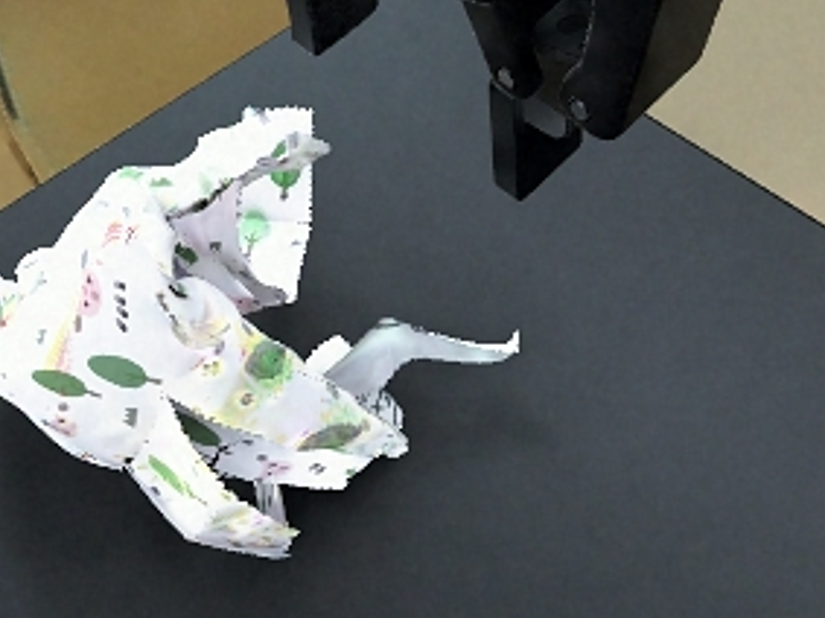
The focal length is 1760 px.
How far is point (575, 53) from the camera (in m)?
0.33
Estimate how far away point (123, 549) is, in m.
0.59
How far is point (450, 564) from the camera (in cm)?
54.9
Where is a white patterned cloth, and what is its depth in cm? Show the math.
Location: (118, 290)
Endpoints: (95, 195), (353, 475)
Size in pixels = √((353 - 95)² + (475 - 195)²) = 381 px
Real size ≈ 12.6 cm
Depth = focal length × real size / size in pixels = 1760 × 12.6 / 381 = 58.2 cm
